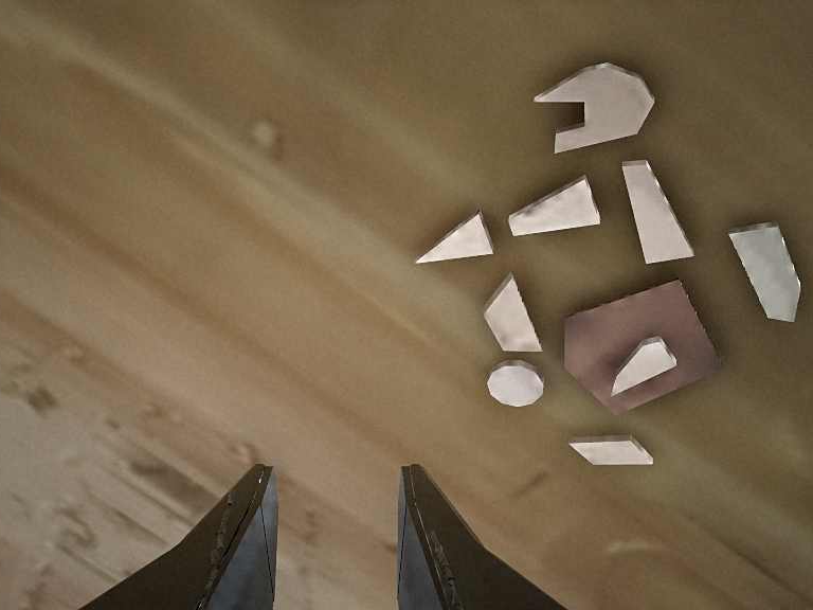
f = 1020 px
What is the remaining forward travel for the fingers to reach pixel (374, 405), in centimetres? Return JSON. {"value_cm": 3.9}
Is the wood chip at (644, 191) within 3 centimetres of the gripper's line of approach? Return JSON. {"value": false}
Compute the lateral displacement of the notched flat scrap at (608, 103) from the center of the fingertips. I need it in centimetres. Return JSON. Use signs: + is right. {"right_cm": 3.9}
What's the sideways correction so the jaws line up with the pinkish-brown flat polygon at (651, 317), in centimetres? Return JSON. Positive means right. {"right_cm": 5.1}
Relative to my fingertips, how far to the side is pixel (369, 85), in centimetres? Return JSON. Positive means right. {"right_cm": 0.4}
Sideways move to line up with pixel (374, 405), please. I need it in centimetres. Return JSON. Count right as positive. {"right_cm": 0.6}
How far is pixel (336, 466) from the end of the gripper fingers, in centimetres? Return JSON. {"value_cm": 6.7}
